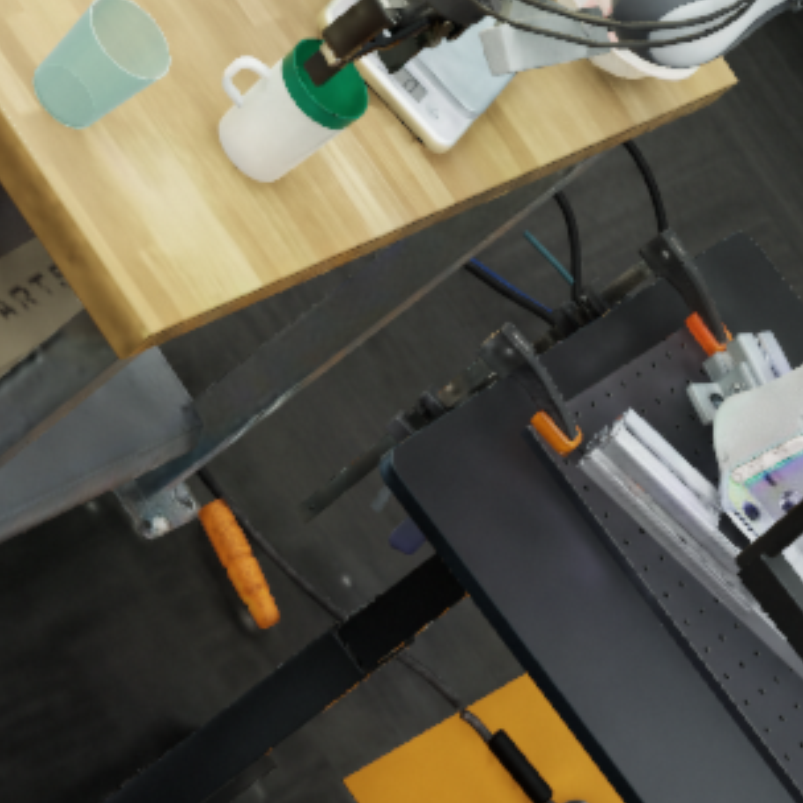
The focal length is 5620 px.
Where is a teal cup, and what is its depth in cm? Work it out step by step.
Location: (91, 59)
Edge pixels: (51, 116), (150, 17)
Apparent size = sqrt((150 - 51)^2 + (116 - 17)^2) = 140 px
Real size: about 10.5 cm
Distance from the camera = focal length * real size / apparent size = 5620 * 10.5 / 140 = 421.5 cm
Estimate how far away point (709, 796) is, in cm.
417.8
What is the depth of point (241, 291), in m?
4.246
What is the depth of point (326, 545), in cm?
535.6
